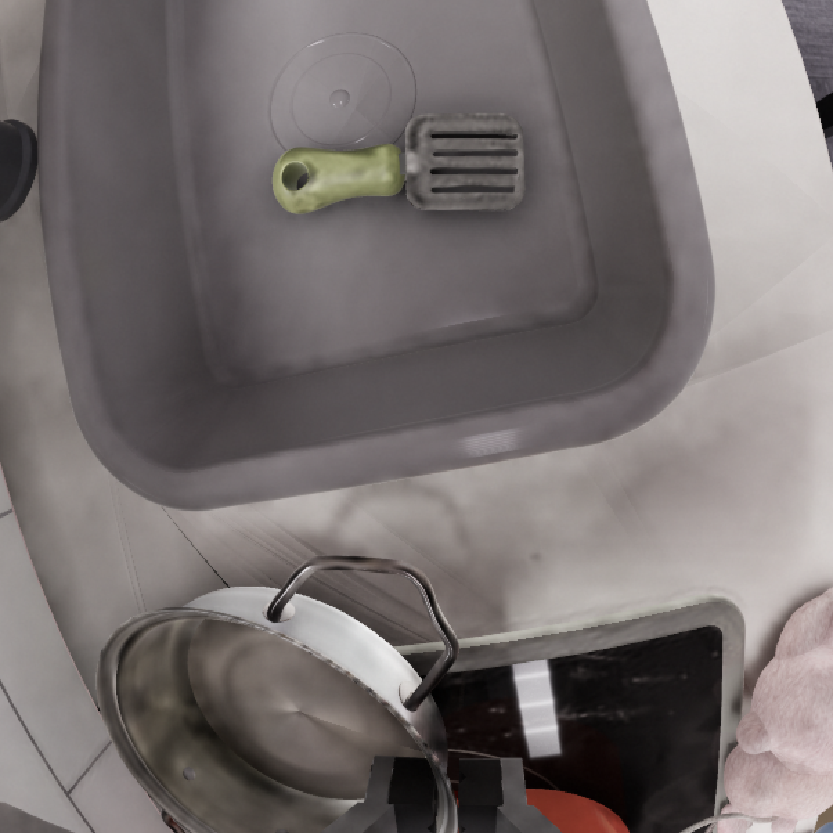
Along its own axes, the gripper should go toward the pink plush animal at <797, 703> by 95 mm right and 6 mm up.
You point straight at the slotted spatula at <378, 179> after moving 24 mm left and 150 mm up.
Along the gripper's pointing direction, the slotted spatula at <378, 179> lies ahead of the fingertips by 81 mm.
